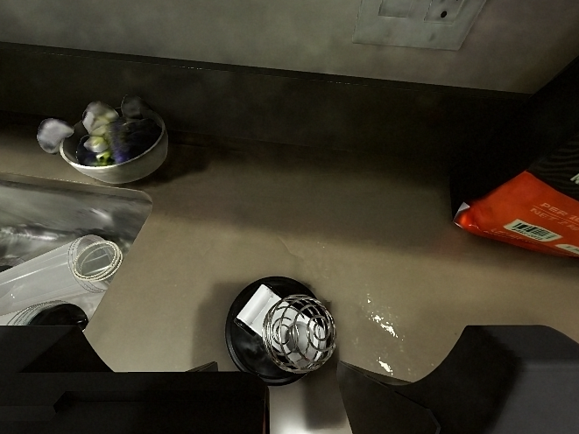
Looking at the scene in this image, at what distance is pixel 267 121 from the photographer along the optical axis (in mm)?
357

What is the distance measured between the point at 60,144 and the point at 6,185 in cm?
14.3

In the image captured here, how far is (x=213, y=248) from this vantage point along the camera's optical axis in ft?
0.91

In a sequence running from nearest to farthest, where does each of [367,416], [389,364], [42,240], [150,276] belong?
[367,416] < [389,364] < [150,276] < [42,240]

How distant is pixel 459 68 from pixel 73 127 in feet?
1.61

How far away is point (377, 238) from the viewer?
0.963 ft

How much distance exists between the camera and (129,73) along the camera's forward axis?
32.4cm

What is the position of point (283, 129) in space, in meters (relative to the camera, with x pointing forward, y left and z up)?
(0.366, 0.011, 0.135)

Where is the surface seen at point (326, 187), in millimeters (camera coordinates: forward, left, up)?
(337, -51, 42)

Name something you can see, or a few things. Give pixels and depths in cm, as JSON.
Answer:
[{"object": "wire whisk ball", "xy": [264, 337], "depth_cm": 15.7}]

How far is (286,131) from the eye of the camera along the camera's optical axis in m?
0.37

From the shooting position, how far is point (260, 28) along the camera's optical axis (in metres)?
0.28

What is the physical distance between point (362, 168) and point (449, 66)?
15.2cm

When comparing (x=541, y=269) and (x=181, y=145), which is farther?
(x=181, y=145)

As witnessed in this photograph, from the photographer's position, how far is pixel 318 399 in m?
0.20

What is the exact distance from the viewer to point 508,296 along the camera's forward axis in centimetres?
25.9

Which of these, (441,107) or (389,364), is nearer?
(389,364)

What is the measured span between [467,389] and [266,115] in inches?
14.22
